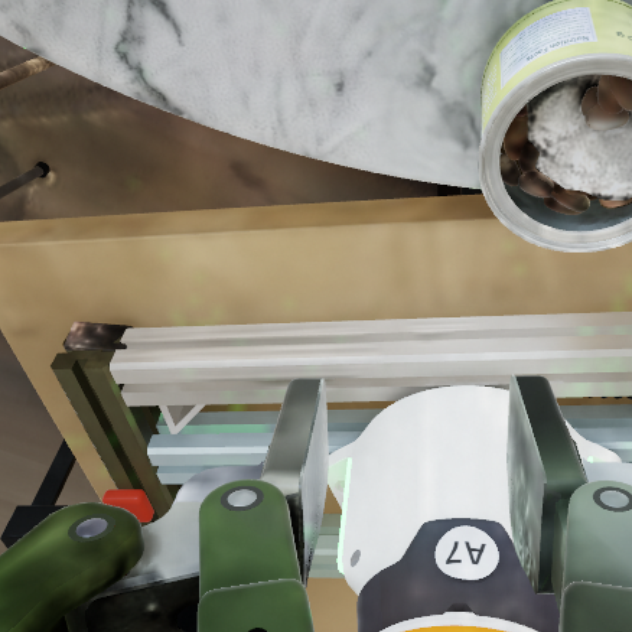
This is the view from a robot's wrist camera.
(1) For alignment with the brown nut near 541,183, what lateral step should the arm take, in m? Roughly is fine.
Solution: right: 0.06
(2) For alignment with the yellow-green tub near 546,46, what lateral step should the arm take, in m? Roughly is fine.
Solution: right: 0.05
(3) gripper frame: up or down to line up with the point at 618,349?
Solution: down
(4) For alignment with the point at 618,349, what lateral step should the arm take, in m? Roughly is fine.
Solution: right: 0.12
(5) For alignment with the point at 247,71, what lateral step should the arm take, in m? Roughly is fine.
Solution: left: 0.07
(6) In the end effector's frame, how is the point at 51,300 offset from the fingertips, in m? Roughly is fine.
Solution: left: 0.22, then down: 0.11, then forward: 0.34
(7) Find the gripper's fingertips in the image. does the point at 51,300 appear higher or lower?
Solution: higher
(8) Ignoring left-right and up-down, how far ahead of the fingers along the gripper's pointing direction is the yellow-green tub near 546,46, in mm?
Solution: 191
